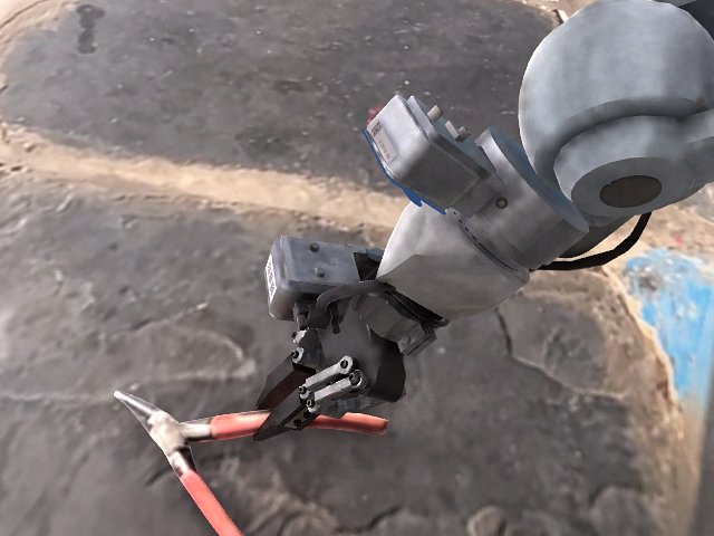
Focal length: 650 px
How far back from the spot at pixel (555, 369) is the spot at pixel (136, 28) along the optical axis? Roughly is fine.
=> 32 cm.
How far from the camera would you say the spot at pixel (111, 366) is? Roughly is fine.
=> 50 cm.
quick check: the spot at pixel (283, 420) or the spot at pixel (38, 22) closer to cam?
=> The spot at pixel (283, 420).
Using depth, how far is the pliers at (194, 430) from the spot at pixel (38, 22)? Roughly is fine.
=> 67 cm.
